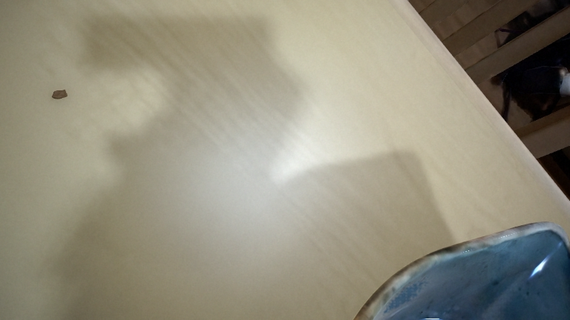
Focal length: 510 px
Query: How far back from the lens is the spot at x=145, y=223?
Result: about 25.8 centimeters
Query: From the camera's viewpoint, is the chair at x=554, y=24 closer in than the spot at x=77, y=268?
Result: no
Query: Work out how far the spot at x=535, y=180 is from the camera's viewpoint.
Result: about 43.0 centimeters
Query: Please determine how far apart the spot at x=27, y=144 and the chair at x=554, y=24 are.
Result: about 52.9 centimeters
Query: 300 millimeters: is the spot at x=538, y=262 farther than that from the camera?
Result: no
